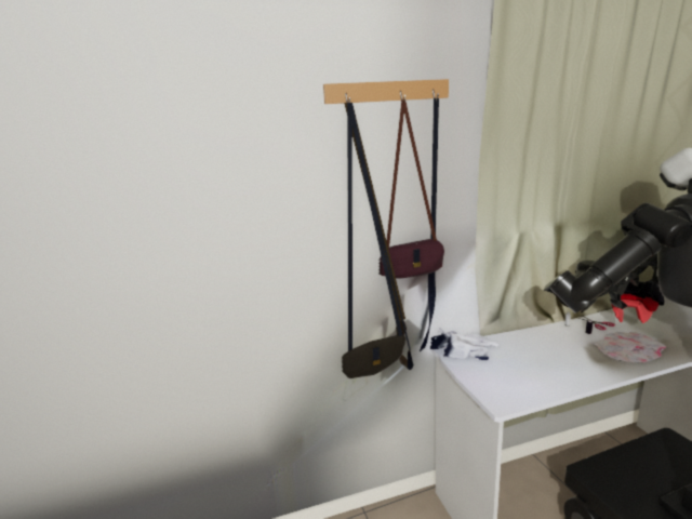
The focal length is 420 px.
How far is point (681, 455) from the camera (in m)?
1.680
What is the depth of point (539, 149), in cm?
163.3
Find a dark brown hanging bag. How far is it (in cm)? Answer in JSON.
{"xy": [371, 353], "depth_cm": 156.0}
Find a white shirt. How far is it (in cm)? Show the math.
Position in the image: (469, 343)
Edge pixels: (430, 340), (487, 350)
Apparent span = √((487 − 430)² + (350 − 340)²) = 58 px
Actual span ≈ 22.0 cm
Depth = focal length × actual span / apparent span = 420 × 22.0 / 58 = 159.3 cm
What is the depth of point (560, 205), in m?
1.757
